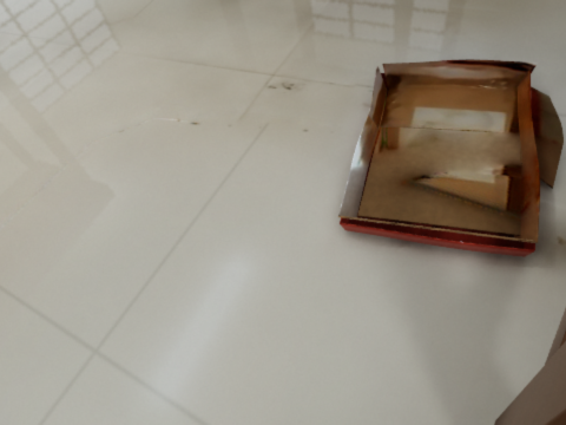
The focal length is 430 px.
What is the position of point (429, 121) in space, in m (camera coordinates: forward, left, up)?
(0.678, -0.227, 0.142)

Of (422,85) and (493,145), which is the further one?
(422,85)

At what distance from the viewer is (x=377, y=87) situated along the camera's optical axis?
2.389ft

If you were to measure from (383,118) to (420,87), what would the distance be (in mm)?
90

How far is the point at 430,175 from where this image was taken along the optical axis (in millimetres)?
615

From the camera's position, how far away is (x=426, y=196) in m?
0.596

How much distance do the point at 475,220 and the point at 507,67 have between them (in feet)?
0.928

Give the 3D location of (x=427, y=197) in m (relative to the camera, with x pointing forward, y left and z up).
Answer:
(0.594, -0.195, 0.020)

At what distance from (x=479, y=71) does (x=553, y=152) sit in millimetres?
176

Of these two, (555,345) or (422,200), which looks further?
(422,200)

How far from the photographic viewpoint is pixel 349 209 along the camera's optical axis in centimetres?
59.7

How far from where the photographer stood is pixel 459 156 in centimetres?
62.5

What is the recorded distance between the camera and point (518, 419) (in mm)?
311

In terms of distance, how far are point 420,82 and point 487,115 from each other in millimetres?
127

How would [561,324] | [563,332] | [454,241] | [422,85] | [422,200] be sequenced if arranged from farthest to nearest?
1. [422,85]
2. [422,200]
3. [454,241]
4. [561,324]
5. [563,332]

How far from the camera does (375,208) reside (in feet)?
1.971

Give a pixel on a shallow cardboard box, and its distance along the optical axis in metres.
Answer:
[435,137], 0.655 metres

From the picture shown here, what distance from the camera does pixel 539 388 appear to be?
284 mm
